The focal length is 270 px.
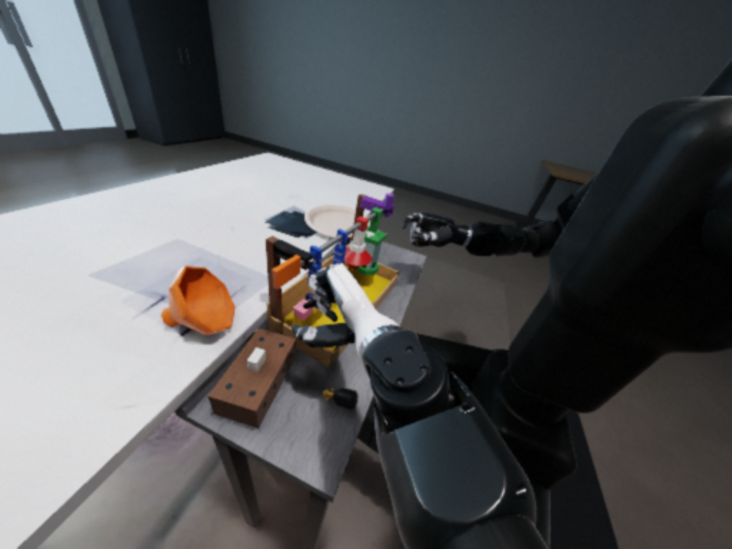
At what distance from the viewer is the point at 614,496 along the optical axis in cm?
103.2

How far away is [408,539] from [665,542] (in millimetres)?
1528

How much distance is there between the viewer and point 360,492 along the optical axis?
91.3 centimetres

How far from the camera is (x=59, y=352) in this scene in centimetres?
38.3

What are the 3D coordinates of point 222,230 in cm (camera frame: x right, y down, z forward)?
(-38.0, -11.5, 70.8)

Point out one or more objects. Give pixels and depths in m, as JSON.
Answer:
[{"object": "funnel", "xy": [195, 303], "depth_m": 0.469}, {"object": "brown block", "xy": [246, 398], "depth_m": 0.374}, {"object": "bulb", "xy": [338, 396], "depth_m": 0.434}, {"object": "green hanging toy", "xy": [371, 238], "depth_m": 0.609}]

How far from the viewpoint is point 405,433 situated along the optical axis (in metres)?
0.176

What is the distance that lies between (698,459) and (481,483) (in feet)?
6.352

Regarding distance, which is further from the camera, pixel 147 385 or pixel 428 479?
pixel 147 385

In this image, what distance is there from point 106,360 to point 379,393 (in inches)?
16.61

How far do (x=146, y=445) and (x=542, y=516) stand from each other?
1.167 meters

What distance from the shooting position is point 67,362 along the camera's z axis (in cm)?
37.4

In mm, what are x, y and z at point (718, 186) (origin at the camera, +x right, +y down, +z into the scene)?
(323, -81, 246)

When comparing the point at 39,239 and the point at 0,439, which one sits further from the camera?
the point at 39,239

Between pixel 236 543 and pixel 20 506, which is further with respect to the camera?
pixel 236 543

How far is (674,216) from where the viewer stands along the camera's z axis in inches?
10.74

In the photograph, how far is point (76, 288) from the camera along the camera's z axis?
48.0 centimetres

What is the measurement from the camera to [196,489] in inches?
33.44
